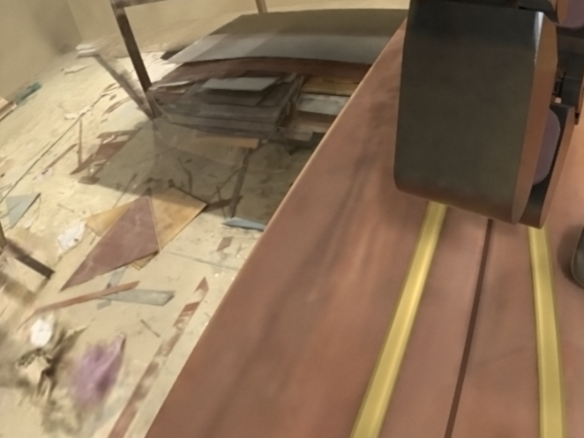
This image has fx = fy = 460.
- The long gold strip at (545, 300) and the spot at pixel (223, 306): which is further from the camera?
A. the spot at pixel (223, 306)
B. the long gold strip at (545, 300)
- A.
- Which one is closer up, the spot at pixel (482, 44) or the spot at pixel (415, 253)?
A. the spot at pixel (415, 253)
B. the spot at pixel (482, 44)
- B.
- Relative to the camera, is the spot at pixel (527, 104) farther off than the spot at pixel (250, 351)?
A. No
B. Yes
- A.
